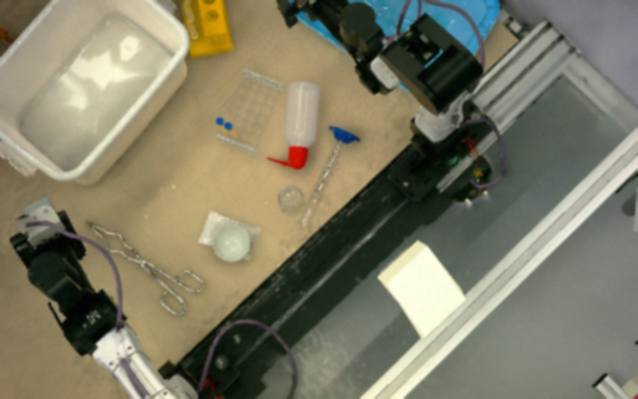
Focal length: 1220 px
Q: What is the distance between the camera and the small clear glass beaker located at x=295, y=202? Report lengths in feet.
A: around 6.7ft
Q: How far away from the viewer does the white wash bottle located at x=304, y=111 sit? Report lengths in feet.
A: around 6.9ft
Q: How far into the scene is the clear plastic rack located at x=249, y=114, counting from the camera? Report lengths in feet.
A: around 7.1ft
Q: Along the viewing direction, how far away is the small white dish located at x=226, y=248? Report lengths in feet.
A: around 6.9ft
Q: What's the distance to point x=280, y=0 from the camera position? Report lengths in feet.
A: around 6.6ft
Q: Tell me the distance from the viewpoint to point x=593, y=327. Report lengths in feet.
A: around 6.8ft
